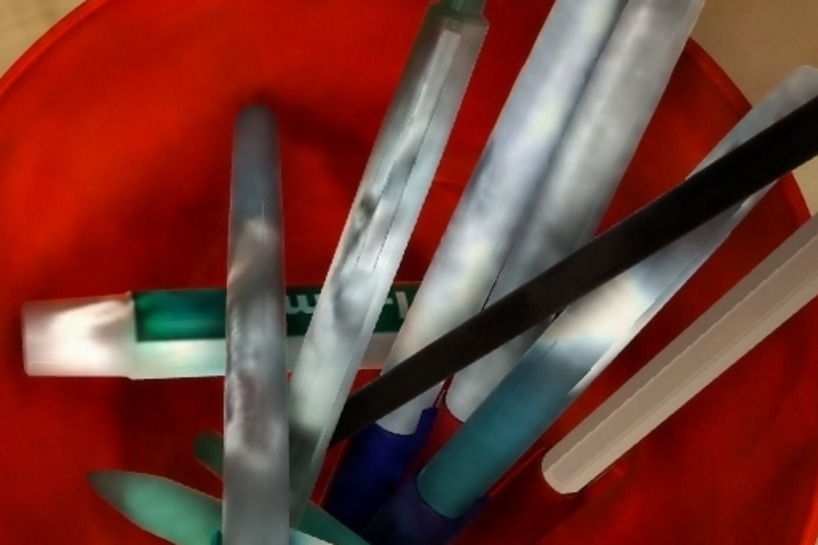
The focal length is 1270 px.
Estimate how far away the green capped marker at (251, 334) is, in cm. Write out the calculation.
Real size ≈ 1.0 cm
Opposite edges: (225, 334), (285, 334)
Size in pixels = 285 − 225 = 60 px
Depth = focal length × real size / size in pixels = 1270 × 1.0 / 60 = 21.2 cm
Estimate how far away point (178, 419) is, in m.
0.27
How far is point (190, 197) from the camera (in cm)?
25.5
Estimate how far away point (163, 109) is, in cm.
22.4
